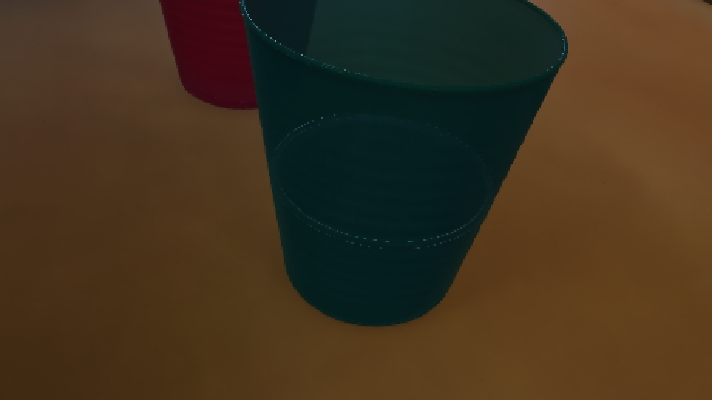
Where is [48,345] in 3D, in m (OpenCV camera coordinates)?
(-0.077, 0.036, 0.153)

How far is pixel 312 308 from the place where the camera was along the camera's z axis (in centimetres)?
16.9

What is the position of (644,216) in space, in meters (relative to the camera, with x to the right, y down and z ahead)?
(0.112, 0.007, 0.217)

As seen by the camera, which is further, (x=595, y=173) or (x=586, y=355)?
(x=595, y=173)

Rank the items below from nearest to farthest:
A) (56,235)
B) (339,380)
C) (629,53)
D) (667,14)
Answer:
(339,380) < (56,235) < (629,53) < (667,14)

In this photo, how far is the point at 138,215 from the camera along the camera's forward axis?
19.3cm

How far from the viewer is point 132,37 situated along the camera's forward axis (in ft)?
0.959

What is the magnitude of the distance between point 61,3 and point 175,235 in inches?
7.81

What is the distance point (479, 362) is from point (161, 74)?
191 millimetres

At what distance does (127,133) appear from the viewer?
228mm

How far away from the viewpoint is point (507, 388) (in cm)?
15.3

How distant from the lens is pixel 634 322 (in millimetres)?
175

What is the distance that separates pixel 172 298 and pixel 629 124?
22.4 cm

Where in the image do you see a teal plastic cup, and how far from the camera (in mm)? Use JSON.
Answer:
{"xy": [385, 118], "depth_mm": 108}

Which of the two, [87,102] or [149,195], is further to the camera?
[87,102]

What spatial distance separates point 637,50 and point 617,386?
0.883 feet

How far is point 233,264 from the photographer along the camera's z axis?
179mm

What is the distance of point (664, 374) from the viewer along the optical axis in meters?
0.160
